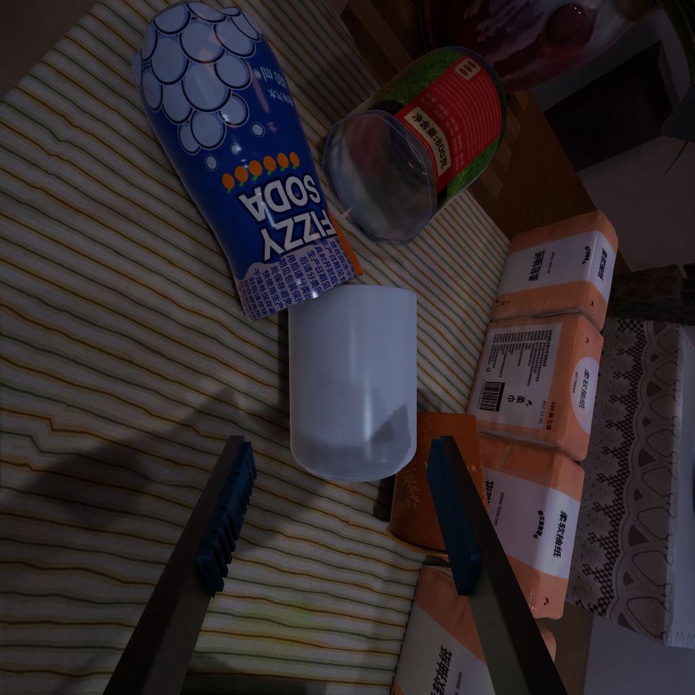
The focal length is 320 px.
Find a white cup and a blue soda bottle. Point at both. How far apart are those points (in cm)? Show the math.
White cup: at (360, 438), depth ≈ 15.0 cm
Blue soda bottle: at (241, 127), depth ≈ 12.9 cm
Gap in the image plane ≈ 14.2 cm
Depth gap = 15.0 − 12.9 = 2.1 cm
Straight-line distance = √(gap in the image plane² + depth gap²) = √(14.2² + 2.1²) = 14.4 cm
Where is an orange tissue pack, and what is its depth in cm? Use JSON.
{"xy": [547, 273], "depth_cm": 30.1}
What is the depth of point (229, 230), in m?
0.14
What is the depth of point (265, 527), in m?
0.19
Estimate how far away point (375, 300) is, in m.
0.15
